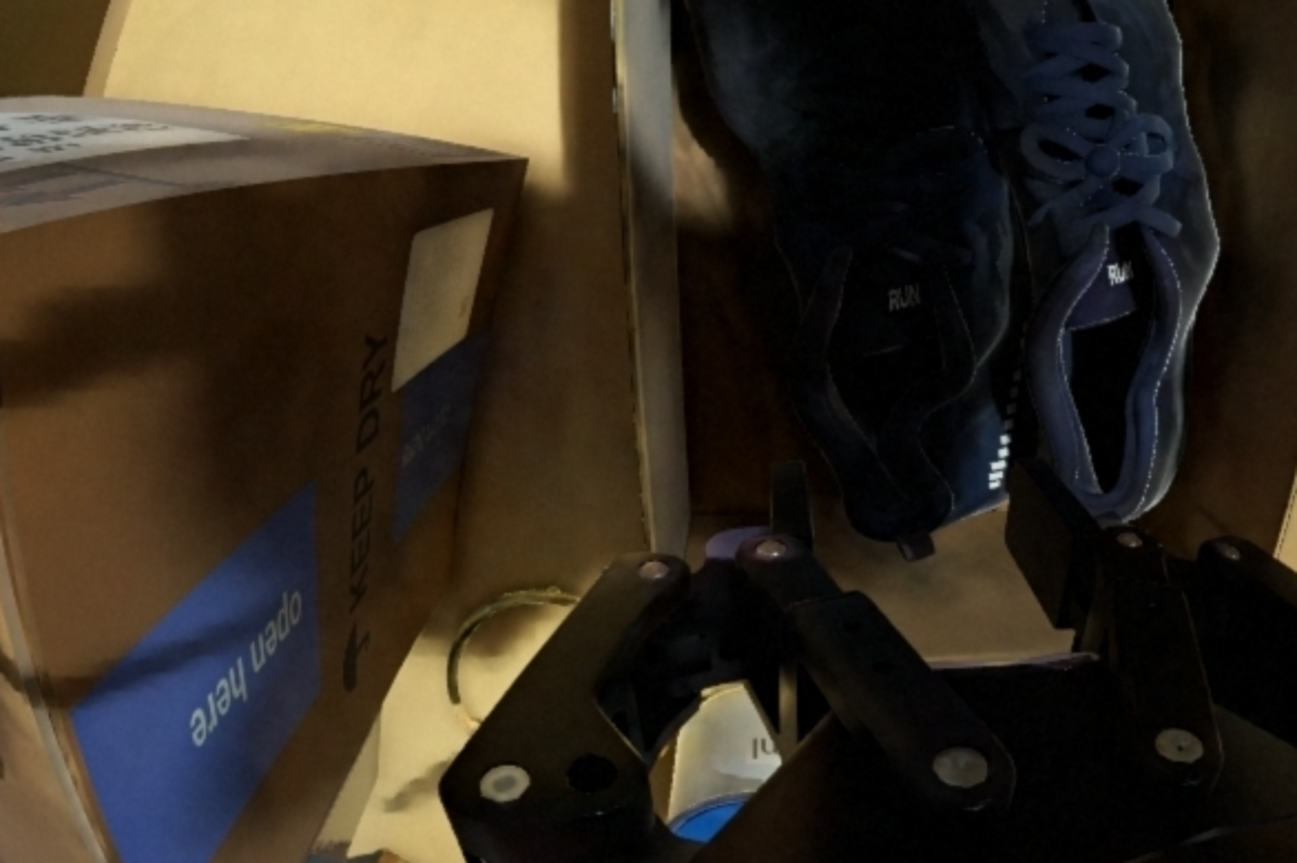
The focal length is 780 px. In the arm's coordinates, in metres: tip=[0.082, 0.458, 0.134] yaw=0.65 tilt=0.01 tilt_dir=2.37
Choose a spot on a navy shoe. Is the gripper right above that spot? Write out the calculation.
Navy shoe: at (1083, 96)
Going straight down, the gripper lands at: (845, 352)
Gap right in the picture ≈ 0.075 m
Gap up in the picture ≈ 0.100 m
Picture right, in the arm's axes = (cos(yaw), sin(yaw)) = (cos(0.65), sin(0.65)) = (0.796, 0.605)
Picture up, in the arm's axes = (-sin(yaw), cos(yaw)) = (-0.605, 0.796)
Move = gap right × picture right + gap up × picture up = 0.075 × (0.796, 0.605) + 0.100 × (-0.605, 0.796) = (-0.001, 0.125) m
New position = tip + move = (0.082, 0.458) + (-0.001, 0.125) = (0.081, 0.583) m
Length of the move = √((-0.001)² + 0.125²) = 0.125 m
Lined up (within 0.02 m)? 0.125 ≥ 0.02, so no
